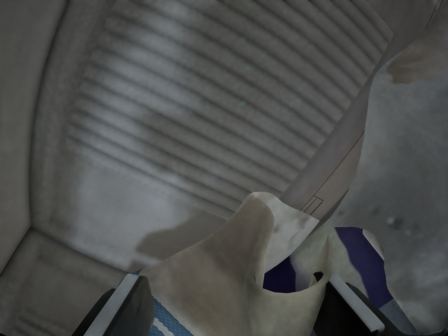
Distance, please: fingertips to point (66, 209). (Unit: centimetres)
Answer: 18.3 cm.
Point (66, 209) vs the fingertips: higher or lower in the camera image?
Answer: Higher.
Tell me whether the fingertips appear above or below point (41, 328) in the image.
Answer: Above.
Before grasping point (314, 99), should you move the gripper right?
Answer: Yes.
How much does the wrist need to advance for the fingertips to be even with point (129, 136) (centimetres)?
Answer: 7.6 cm.
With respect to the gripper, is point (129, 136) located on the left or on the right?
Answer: Left.
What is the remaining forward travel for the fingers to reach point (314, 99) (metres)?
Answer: 0.073 m.
